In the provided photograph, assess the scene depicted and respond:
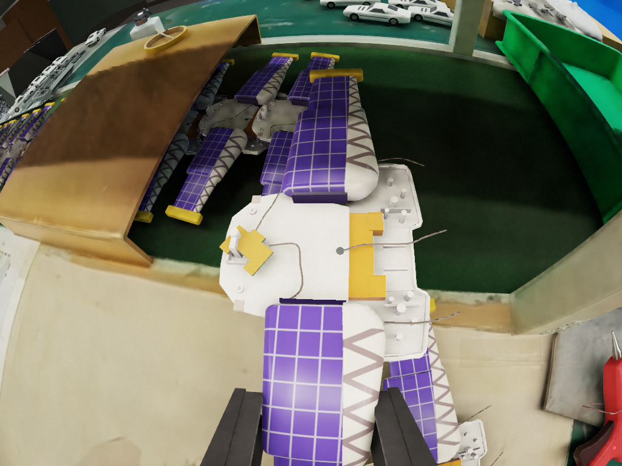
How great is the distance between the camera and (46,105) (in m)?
0.479

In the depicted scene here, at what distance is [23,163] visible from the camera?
309 mm

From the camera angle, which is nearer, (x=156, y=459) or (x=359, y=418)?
(x=359, y=418)

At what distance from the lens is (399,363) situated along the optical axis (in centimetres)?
18.1

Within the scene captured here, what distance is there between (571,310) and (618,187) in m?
0.219

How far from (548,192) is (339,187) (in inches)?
11.58

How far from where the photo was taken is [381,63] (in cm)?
40.5

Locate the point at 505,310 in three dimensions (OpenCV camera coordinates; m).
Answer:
(0.167, 0.067, 0.212)

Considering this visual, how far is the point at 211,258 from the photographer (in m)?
0.275

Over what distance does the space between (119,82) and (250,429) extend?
19.54 inches

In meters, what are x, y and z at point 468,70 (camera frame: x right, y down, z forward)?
(0.258, -0.266, 0.388)

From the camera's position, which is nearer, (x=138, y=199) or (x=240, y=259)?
(x=240, y=259)

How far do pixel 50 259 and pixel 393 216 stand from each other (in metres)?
0.413

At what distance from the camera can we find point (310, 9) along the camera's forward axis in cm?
52.8

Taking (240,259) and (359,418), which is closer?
(359,418)

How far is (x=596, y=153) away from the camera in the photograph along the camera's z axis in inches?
9.11

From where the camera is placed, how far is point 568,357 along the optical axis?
0.572 ft
